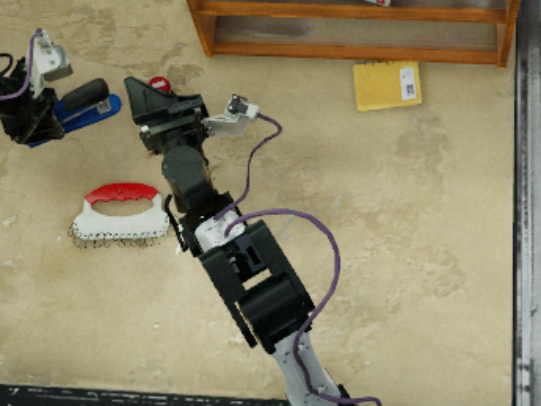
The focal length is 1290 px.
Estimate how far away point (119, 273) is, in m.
1.95
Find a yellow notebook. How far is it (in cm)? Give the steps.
Location: (370, 82)
Opposite edges: (356, 88), (419, 80)
Span in pixels = √((419 − 356)² + (88 − 80)²) = 64 px
Real span ≈ 10.2 cm
Distance from the camera = focal length × real span / span in pixels = 1290 × 10.2 / 64 = 205.6 cm
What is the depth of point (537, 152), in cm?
201.2
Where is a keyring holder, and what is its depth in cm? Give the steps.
Location: (90, 224)
Opposite edges: (119, 183), (119, 237)
Span in pixels = 237 − 183 = 54 px
Real span ≈ 8.6 cm
Distance from the camera = focal length × real span / span in pixels = 1290 × 8.6 / 54 = 205.4 cm
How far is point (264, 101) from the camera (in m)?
2.06
